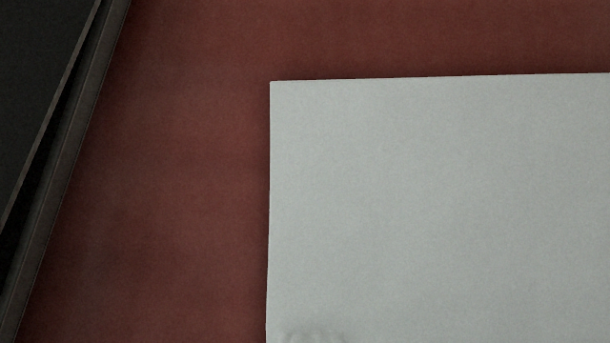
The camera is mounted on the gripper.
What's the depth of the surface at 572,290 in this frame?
It's roughly 9.8 centimeters from the lens.
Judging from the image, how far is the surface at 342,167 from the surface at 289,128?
That's roughly 0.9 centimeters.
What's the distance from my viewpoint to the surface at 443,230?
Roughly 9.7 centimeters.
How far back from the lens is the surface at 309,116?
Close to 9.6 centimeters.
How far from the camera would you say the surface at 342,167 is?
Around 9.6 centimeters.
